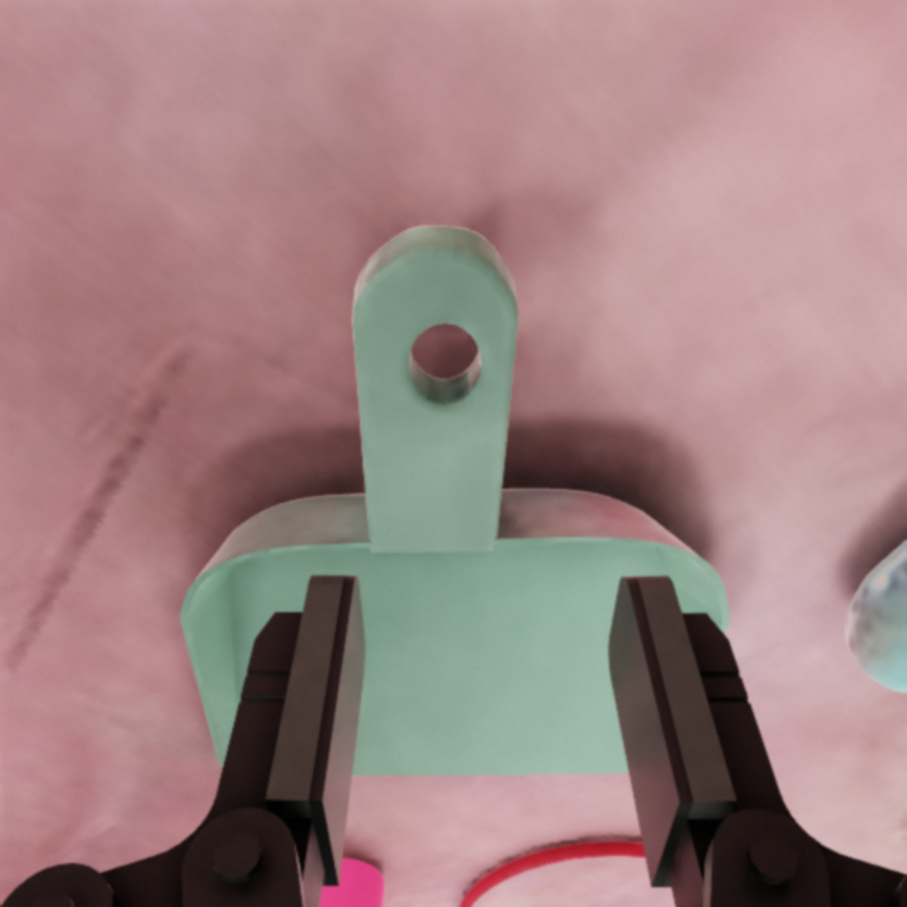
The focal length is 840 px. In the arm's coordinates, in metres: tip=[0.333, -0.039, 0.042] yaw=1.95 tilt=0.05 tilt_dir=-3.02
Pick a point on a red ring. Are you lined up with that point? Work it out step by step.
Red ring: at (620, 848)
Spot straight below the gripper: (477, 455)
Error right in the image ≈ 0.057 m
Error up in the image ≈ -0.202 m
Image right, in the arm's axes = (cos(yaw), sin(yaw)) = (cos(1.95), sin(1.95)) = (-0.370, 0.929)
Image up, in the arm's axes = (-sin(yaw), cos(yaw)) = (-0.929, -0.370)
Move = error right × image right + error up × image up = 0.057 × (-0.370, 0.929) + (-0.202) × (-0.929, -0.370) = (0.167, 0.128) m
Target = tip + move = (0.333, -0.039) + (0.167, 0.128) = (0.500, 0.089) m
Length of the move = √(0.167² + 0.128²) = 0.210 m
Lined up (within 0.02 m)? 0.210 ≥ 0.02, so no
